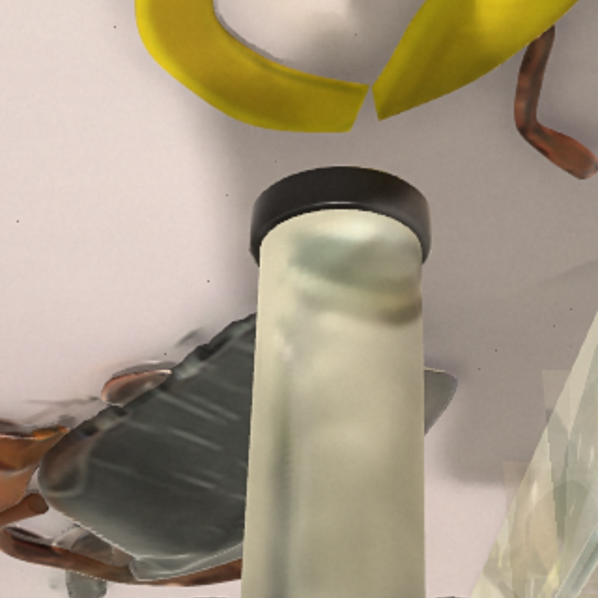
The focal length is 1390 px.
So how far away from us is the reddish-brown bent strip at [583, 167] in this picture? Measure in millimeters. Just the number. 238
Which one's further back, the cream thread spool at [314, 595] or pixel [266, 66]? pixel [266, 66]
So how far is the cream thread spool at [314, 595] from pixel [548, 156]? Measure in millimeters. Just the number. 136
How far does the camera sit from pixel [449, 397]? Measure in millimeters. Just the number. 325
